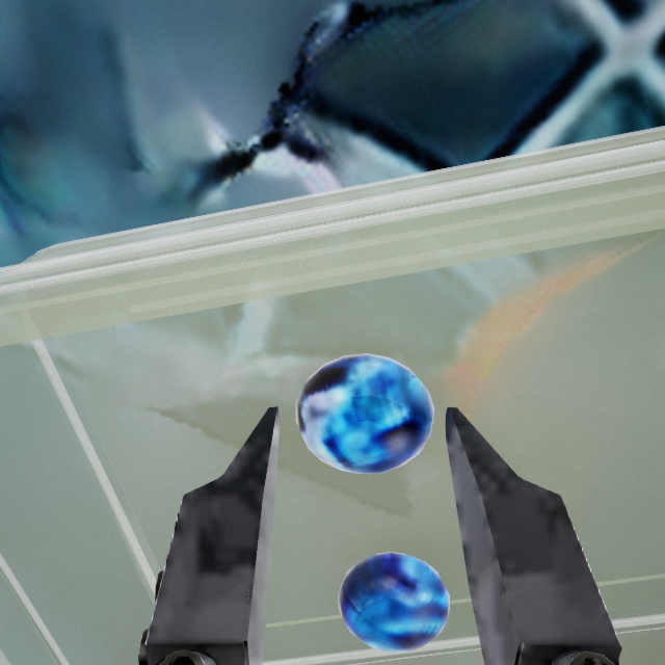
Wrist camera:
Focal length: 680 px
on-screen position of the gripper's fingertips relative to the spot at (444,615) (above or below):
above
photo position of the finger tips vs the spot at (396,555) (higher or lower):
higher
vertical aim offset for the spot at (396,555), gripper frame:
down: 2 in
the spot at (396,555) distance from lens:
7 in
